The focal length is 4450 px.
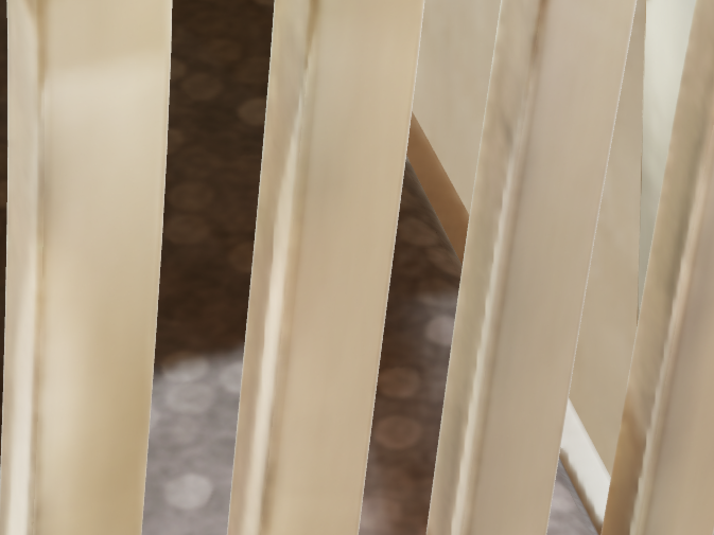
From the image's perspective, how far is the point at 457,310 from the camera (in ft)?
2.578

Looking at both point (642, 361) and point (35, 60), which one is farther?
point (642, 361)

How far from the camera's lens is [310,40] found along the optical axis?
68.8 centimetres

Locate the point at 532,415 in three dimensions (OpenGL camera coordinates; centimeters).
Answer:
(3.2, -2.7, -80.3)

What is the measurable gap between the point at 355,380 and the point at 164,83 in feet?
0.329

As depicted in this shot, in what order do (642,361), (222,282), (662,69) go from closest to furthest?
1. (642,361)
2. (662,69)
3. (222,282)

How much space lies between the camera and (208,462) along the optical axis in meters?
1.078

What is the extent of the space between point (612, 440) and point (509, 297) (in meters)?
0.612

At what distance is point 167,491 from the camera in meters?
1.070

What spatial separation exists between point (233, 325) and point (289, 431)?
357 millimetres

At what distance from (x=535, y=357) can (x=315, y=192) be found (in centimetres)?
8.8

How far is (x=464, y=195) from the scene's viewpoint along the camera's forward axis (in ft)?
4.734

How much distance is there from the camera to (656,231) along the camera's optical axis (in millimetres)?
810

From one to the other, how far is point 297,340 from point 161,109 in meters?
0.074

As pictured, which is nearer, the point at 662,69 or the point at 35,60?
the point at 35,60

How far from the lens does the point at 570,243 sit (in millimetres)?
771

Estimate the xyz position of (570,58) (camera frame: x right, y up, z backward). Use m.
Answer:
(0.035, 0.034, -0.732)

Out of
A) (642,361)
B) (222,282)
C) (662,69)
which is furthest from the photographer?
(222,282)

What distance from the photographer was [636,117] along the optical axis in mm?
1286

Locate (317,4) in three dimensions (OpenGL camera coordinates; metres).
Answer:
(-0.006, 0.040, -0.682)

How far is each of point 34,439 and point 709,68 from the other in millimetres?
137

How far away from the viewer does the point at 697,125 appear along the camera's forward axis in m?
0.782
